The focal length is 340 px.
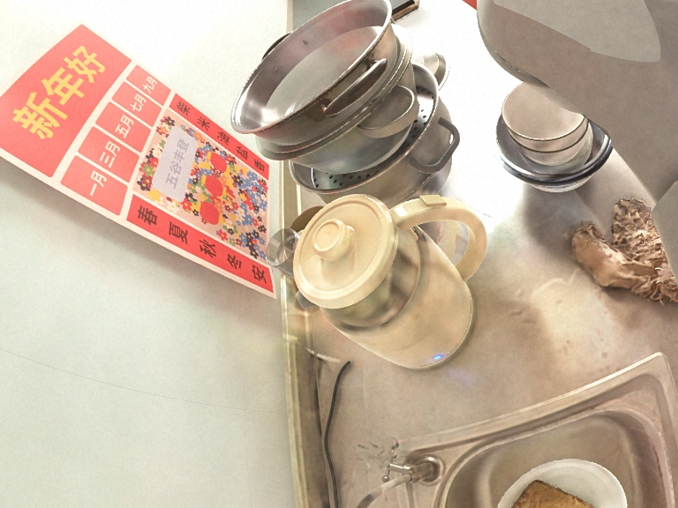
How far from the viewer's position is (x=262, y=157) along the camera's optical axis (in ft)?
2.372

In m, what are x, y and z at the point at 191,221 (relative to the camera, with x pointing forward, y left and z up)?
(0.470, 0.218, 0.048)

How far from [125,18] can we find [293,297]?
0.667 metres

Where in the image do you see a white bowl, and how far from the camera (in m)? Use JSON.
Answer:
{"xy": [558, 159], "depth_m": 0.354}

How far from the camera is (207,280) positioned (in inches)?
18.22

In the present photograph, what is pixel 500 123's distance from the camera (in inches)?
17.12

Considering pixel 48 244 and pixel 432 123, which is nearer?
pixel 48 244

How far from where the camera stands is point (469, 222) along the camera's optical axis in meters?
0.337

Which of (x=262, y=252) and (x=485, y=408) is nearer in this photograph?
(x=485, y=408)

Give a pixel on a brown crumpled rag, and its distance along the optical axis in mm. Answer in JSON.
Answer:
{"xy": [651, 269], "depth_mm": 276}

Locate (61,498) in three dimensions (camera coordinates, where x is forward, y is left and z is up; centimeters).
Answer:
(17.6, 25.1, -22.2)

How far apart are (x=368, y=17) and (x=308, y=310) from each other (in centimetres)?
50.5

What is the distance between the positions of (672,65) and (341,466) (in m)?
0.557

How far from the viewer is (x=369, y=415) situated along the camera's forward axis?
46.0cm

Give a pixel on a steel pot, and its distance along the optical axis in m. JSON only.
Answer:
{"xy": [351, 153], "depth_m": 0.426}

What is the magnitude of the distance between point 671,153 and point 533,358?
343 mm

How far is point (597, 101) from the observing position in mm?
107

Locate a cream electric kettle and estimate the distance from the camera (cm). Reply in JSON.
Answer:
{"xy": [380, 286], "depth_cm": 28.2}

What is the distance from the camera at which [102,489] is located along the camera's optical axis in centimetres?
21.6

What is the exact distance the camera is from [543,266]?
39.9 cm

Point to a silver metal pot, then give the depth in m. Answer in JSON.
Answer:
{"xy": [345, 48], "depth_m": 0.449}

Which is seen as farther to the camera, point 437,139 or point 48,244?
point 437,139
